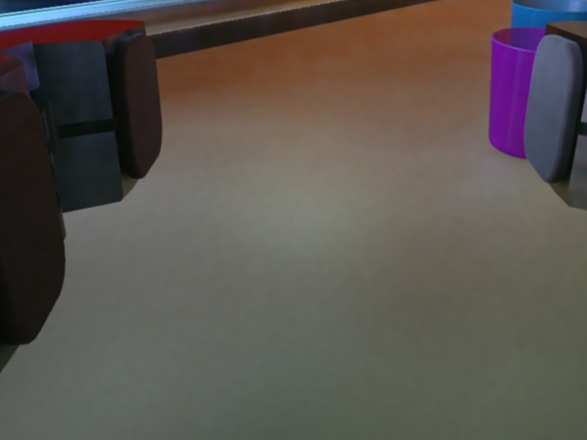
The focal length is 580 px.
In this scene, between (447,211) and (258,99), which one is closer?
(447,211)

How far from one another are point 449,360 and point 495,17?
0.768 metres

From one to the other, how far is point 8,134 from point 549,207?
14.06 inches

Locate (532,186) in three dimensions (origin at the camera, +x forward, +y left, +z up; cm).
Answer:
(39.1, -16.3, 2.3)

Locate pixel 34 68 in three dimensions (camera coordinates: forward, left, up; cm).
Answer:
(9.7, 4.3, 2.5)

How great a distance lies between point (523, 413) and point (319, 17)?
75.5cm

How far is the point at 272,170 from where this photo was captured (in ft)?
1.353

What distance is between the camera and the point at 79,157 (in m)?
0.115

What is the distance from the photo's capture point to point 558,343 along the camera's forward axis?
259 millimetres

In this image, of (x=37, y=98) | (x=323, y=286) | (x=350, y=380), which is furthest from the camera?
(x=323, y=286)

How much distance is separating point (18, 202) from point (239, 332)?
204mm

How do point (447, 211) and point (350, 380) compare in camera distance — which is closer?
point (350, 380)

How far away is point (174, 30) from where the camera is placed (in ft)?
2.335

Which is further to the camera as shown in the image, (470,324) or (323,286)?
(323,286)

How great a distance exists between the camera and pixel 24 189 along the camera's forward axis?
0.239 feet

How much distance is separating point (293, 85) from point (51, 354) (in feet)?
1.282

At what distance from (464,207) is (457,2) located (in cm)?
73.6

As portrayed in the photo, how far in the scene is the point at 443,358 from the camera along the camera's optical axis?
0.252 metres

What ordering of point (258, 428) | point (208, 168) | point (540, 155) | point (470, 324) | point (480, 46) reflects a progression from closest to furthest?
point (540, 155), point (258, 428), point (470, 324), point (208, 168), point (480, 46)

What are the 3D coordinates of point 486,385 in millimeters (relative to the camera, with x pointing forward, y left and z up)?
(238, -80, -68)

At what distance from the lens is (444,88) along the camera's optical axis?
0.574m

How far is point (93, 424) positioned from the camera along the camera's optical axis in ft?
0.733

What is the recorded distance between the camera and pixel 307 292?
0.292 meters
